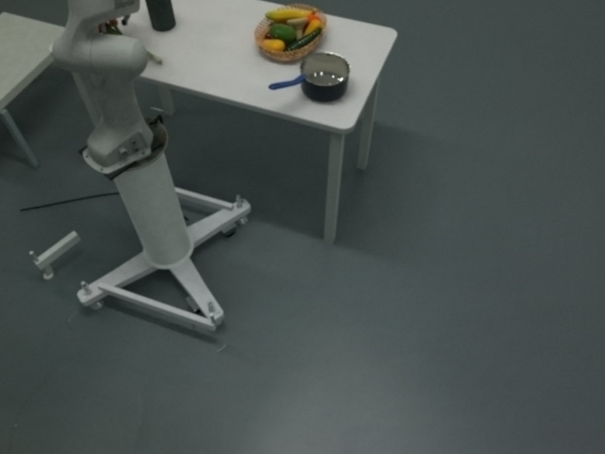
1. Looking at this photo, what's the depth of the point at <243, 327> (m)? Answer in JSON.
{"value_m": 2.11}
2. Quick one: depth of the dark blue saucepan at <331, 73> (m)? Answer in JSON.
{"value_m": 1.83}
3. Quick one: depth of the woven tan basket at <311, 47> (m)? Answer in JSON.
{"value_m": 1.88}
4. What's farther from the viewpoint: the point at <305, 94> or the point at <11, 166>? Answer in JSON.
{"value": "point at <11, 166>"}
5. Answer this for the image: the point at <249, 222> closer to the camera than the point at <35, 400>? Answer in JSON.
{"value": false}
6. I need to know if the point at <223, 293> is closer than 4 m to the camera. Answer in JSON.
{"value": true}
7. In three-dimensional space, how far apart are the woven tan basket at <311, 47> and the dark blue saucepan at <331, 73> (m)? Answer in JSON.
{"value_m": 0.14}
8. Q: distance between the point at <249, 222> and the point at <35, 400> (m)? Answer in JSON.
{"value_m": 1.08}
